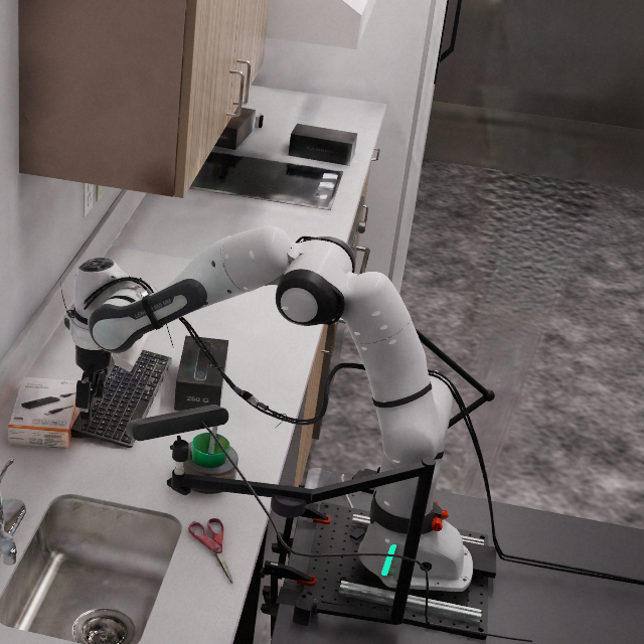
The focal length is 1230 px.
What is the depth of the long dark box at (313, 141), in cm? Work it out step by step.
Real size ≈ 21.1 cm
Opposite edges: (290, 138), (355, 149)
Size in the image = √((355 − 290)² + (149 − 138)²) = 66 px
Depth = focal length × real size ÷ size in the image = 1230 × 21.1 ÷ 66 = 393.2 cm
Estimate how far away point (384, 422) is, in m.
2.224
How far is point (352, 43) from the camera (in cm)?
317.9
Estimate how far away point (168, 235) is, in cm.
345.6
